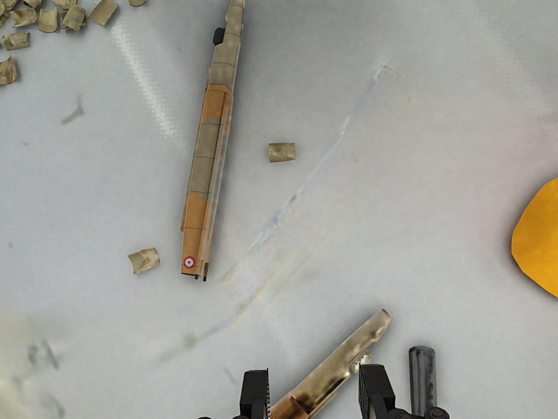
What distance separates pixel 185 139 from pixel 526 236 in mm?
192

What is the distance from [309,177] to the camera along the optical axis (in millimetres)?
255

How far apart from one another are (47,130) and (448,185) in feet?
0.769

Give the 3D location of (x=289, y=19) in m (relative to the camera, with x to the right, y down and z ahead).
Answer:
(0.007, -0.116, 0.276)

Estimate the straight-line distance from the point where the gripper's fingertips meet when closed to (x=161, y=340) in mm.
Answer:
104

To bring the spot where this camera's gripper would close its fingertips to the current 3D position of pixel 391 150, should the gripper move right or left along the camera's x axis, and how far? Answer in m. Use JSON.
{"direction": "right", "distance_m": 0.051}

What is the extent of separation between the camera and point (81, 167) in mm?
262

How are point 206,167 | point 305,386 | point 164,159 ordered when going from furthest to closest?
point 164,159, point 206,167, point 305,386

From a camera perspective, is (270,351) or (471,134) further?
(471,134)

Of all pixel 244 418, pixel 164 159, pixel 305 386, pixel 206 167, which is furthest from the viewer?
pixel 164 159

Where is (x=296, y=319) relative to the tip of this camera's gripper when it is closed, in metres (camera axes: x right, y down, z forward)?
(-0.003, -0.006, 0.071)

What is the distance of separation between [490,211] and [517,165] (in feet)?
0.103

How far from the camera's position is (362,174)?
25.4 cm

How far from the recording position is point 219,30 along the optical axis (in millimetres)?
262

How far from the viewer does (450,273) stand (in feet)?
0.786

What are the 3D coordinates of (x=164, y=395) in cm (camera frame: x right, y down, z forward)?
(-5.9, 9.6, 23.3)

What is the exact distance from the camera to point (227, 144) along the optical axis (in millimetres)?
259

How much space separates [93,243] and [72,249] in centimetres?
1.2

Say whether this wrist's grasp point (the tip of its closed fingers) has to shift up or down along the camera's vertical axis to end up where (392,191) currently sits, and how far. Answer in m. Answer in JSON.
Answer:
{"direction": "up", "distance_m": 0.074}

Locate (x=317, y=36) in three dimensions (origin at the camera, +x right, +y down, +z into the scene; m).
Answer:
(0.023, -0.105, 0.273)

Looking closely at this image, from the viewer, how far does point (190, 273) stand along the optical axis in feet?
0.753

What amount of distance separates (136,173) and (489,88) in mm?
209

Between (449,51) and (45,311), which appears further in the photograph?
(449,51)

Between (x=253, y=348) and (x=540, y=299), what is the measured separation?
0.151 m

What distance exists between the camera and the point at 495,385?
227mm

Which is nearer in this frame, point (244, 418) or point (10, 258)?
point (244, 418)

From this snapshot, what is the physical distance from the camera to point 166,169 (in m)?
0.260
